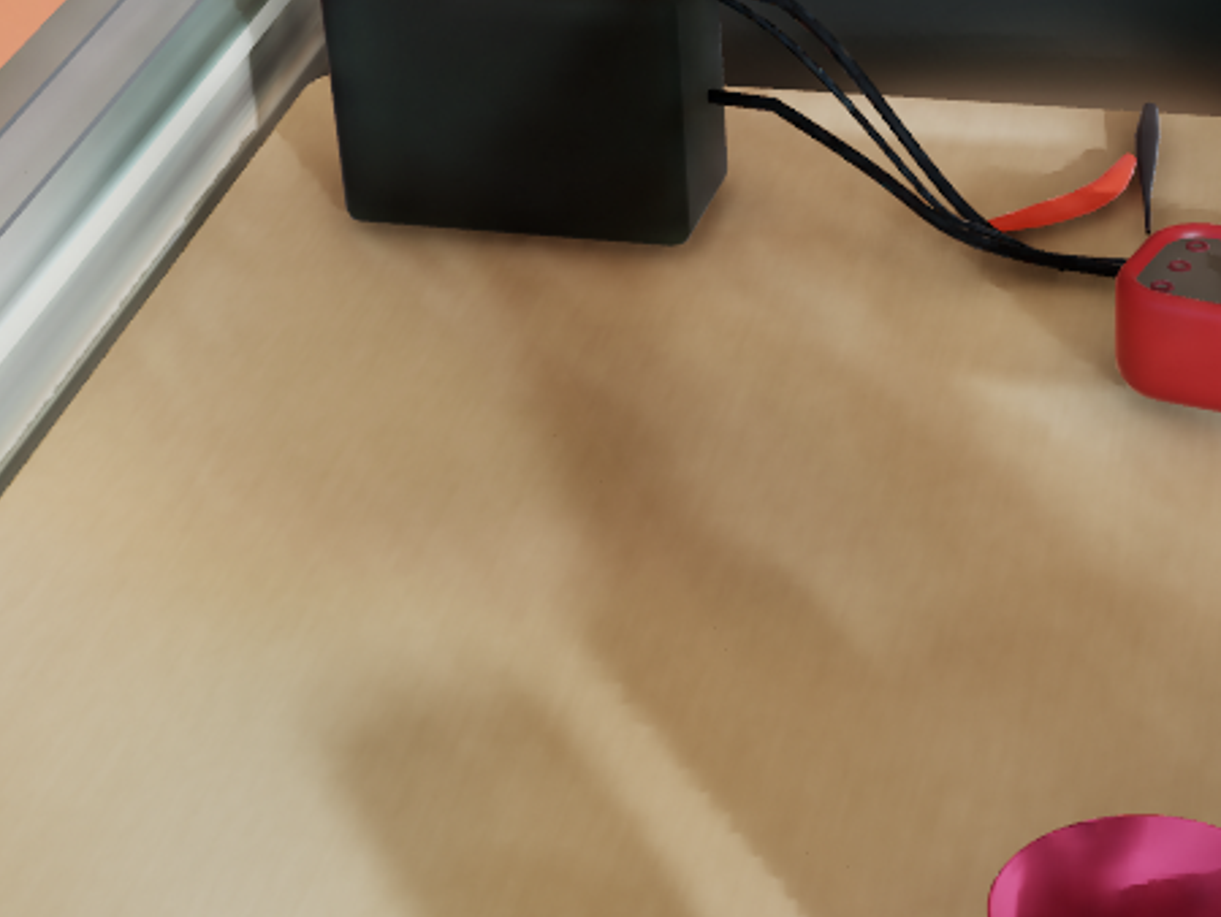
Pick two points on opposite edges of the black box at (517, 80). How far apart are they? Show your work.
Physical size ≈ 14.7 cm
Edge pixels: (328, 69), (707, 93)
Size in pixels = √((707 − 328)² + (93 − 69)²) = 380 px
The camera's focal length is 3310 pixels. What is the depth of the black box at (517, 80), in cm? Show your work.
Distance = focal length × physical size / size in pixels = 3310 × 14.7 / 380 = 128.0 cm
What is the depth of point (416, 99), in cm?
128.4
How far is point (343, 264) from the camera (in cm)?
129.2
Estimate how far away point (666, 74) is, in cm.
125.9
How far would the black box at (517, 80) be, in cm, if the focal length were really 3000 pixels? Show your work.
Distance = focal length × physical size / size in pixels = 3000 × 14.7 / 380 = 116.1 cm
